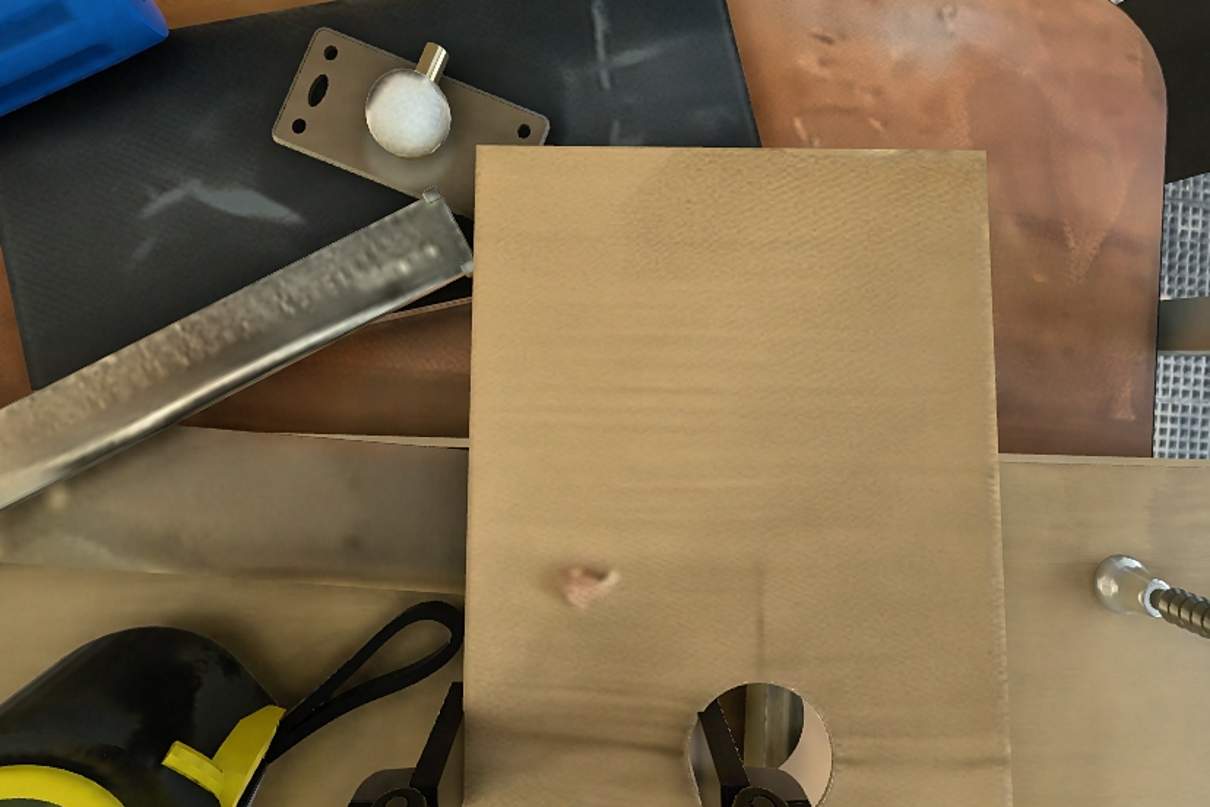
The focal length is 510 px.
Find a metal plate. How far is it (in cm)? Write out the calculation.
Pixel: (421, 108)
Endpoints: (388, 187), (443, 48)
Apparent span = √((443 - 388)² + (187 - 48)²) = 149 px
Real span ≈ 4.6 cm
Depth = focal length × real span / apparent span = 510 × 4.6 / 149 = 15.7 cm
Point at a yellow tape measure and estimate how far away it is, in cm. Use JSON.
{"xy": [117, 743], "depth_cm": 11.1}
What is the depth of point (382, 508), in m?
0.153
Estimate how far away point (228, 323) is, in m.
0.144
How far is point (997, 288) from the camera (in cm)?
19.8
